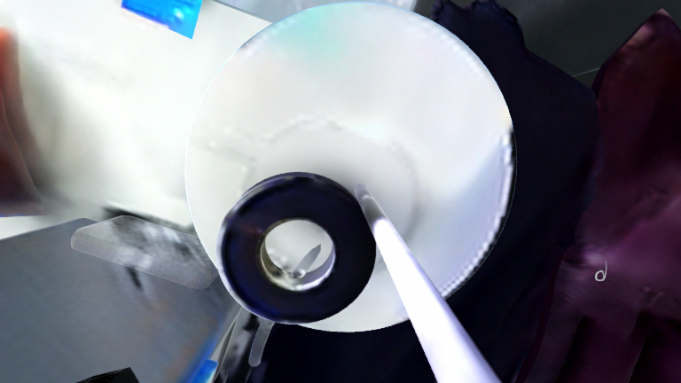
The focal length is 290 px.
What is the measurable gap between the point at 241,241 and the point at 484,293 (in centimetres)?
23.5

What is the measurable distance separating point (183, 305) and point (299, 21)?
197mm

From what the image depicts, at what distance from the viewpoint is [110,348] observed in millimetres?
155

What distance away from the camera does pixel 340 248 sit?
159mm

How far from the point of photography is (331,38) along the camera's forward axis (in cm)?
15.1

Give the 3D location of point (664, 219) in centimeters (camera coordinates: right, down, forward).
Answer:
(27.7, 2.4, 24.9)

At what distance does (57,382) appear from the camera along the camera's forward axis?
131 mm

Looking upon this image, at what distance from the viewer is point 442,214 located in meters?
0.179

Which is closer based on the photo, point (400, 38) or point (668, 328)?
point (400, 38)

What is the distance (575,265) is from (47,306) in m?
0.388

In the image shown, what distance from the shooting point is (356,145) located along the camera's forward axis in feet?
0.540

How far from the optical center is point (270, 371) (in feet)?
0.958

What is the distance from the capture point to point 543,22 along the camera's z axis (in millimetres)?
426

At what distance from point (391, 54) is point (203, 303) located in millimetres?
209

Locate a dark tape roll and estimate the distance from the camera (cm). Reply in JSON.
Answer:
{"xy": [253, 269], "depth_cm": 15.7}

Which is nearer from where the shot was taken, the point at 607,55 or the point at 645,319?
the point at 645,319

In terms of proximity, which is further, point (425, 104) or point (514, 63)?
point (514, 63)

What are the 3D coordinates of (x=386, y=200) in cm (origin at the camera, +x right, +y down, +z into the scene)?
(2.7, 0.6, 17.4)
